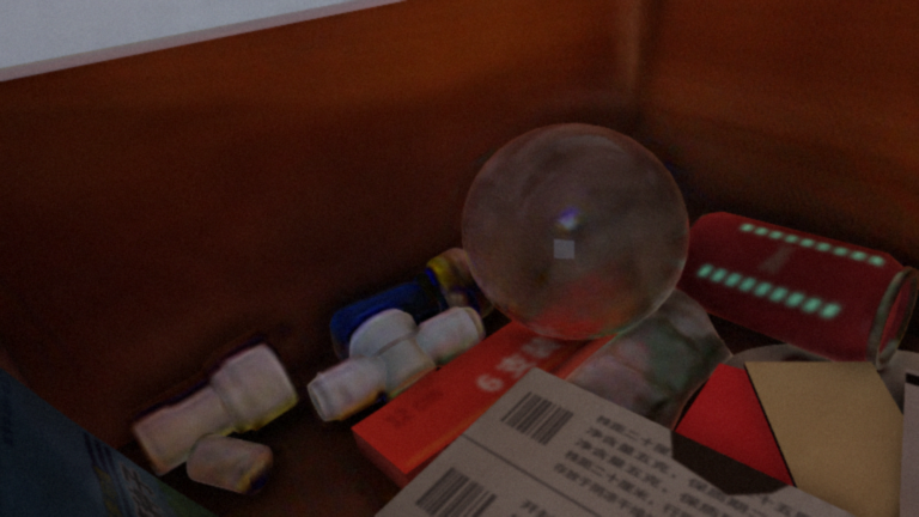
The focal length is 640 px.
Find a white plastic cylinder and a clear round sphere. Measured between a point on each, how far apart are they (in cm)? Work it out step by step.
White plastic cylinder: pixel (158, 427), depth: about 16.0 cm
Clear round sphere: pixel (543, 259), depth: about 15.8 cm
Difference in the image plane: about 10.4 cm
Depth difference = 16.0 - 15.8 = 0.2 cm
Total distance = sqrt(difference in the image plane^2 + depth difference^2) = sqrt(10.4^2 + 0.2^2) = 10.4 cm
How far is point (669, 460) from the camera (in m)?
0.130
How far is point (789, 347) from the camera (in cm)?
18.3
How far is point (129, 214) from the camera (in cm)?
14.8
